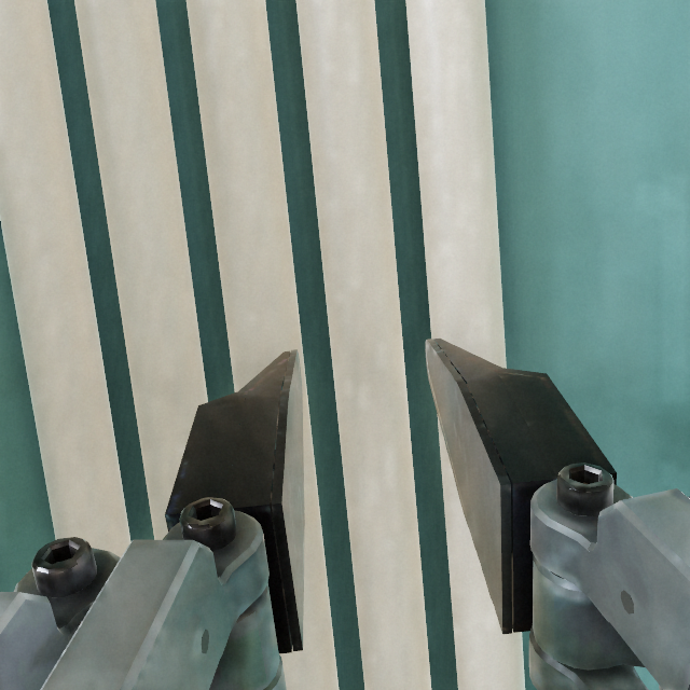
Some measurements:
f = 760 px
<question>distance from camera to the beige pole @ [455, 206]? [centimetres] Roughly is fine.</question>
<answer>15 cm</answer>
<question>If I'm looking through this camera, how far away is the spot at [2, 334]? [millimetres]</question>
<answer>175 mm</answer>
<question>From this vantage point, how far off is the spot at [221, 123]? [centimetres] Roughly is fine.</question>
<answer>15 cm</answer>
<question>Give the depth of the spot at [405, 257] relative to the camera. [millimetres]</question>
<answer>172 mm</answer>
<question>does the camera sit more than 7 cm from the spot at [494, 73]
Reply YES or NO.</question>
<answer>YES</answer>
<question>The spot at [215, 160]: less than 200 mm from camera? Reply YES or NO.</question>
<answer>YES</answer>
